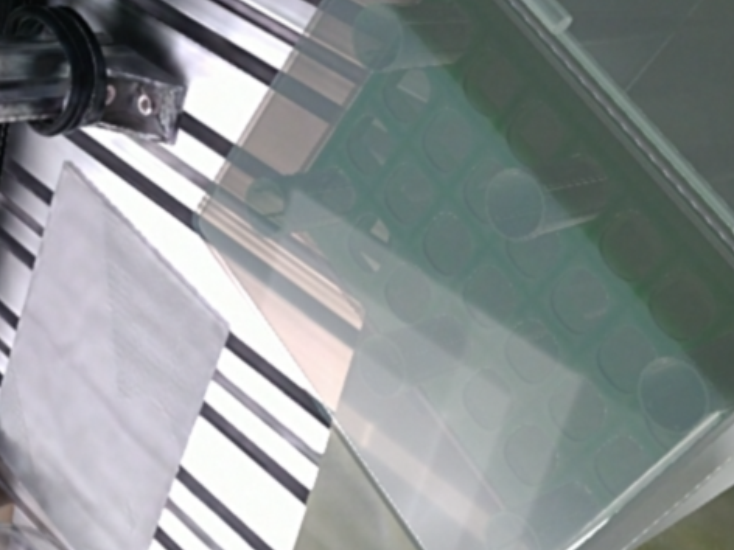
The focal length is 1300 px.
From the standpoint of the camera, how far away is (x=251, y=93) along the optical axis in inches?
21.15

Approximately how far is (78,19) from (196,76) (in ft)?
0.188

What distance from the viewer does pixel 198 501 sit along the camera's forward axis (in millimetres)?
606

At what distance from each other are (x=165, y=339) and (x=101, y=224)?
0.218 ft

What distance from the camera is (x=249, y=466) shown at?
0.577m

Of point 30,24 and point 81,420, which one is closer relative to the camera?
point 30,24

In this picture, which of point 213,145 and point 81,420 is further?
point 81,420

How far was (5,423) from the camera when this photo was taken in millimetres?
708

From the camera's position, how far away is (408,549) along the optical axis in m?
0.518

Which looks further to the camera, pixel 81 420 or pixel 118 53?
pixel 81 420

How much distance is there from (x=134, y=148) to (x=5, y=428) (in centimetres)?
20.4

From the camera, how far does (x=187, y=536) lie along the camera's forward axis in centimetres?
61.7

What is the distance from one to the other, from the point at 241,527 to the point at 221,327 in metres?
0.099

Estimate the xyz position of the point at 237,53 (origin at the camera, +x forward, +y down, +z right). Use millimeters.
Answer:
(556, -96, -56)

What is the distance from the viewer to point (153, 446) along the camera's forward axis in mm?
620

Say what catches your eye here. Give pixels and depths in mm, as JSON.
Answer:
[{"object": "white paper sheet", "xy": [137, 375], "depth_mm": 619}]

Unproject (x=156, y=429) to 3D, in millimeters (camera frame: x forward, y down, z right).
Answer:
(616, 74, -100)

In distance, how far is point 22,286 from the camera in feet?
2.227
